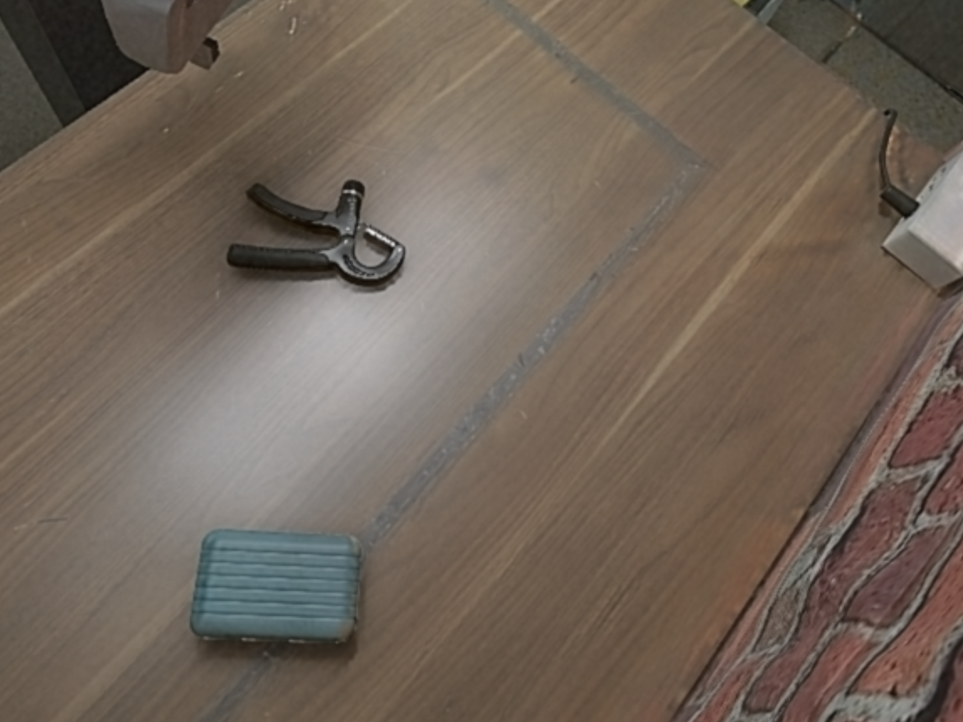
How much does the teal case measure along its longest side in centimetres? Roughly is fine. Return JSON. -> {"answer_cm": 12}
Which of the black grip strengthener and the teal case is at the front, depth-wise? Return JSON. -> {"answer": "teal case"}
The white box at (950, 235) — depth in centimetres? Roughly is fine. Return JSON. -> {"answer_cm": 79}
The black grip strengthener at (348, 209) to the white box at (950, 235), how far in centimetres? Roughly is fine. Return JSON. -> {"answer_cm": 59}
